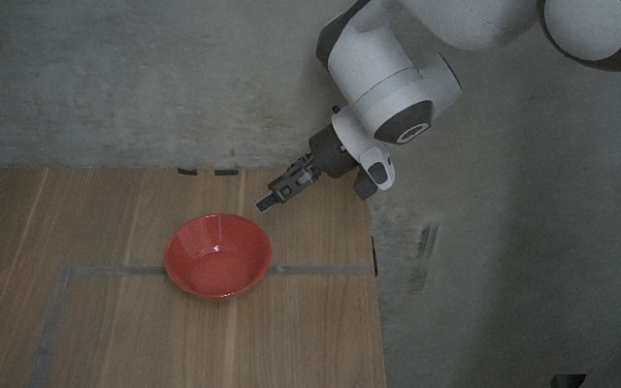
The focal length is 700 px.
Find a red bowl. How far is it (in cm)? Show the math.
Pixel: (219, 247)
Edges: (164, 257), (271, 257)
Size in the image = 271 - 164 = 107 px
Real size ~ 16.0 cm
Distance = focal length * real size / size in the image = 700 * 16.0 / 107 = 104.7 cm
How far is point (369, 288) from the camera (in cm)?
109.1
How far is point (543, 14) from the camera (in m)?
0.546
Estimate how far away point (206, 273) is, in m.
1.098
